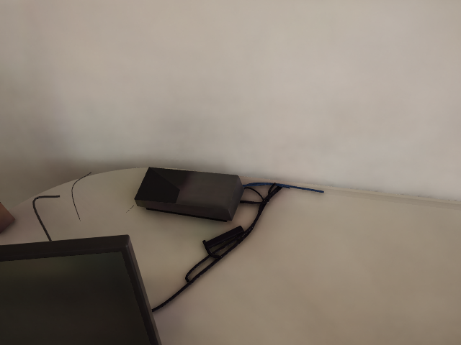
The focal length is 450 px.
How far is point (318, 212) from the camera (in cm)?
115.1
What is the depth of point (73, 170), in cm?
145.6
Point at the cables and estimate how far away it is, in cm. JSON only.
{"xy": [215, 240], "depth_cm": 111.0}
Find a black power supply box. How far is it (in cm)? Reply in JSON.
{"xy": [212, 189], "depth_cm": 117.3}
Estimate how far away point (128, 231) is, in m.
1.17
